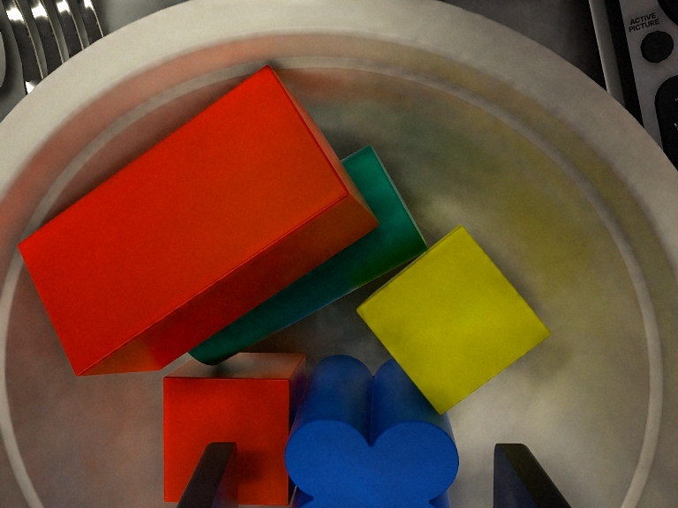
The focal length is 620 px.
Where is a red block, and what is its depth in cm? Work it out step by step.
Position in the image: (201, 235)
Edges: (52, 323), (327, 142)
Span in the image = √((327 − 52)² + (323 − 142)²) = 329 px
Real span ≈ 6.0 cm
Depth = focal length × real span ÷ span in the image = 620 × 6.0 ÷ 329 = 11.3 cm
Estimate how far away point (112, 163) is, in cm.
12.5
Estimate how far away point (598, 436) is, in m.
0.136
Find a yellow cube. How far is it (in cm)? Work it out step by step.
Position in the image: (454, 333)
Edges: (408, 265), (496, 374)
Span in the image = √((496 − 408)² + (374 − 265)²) = 140 px
Real span ≈ 2.9 cm
Depth = focal length × real span ÷ span in the image = 620 × 2.9 ÷ 140 = 12.8 cm
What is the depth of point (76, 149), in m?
0.115
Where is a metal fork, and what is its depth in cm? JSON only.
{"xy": [23, 38], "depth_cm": 16.1}
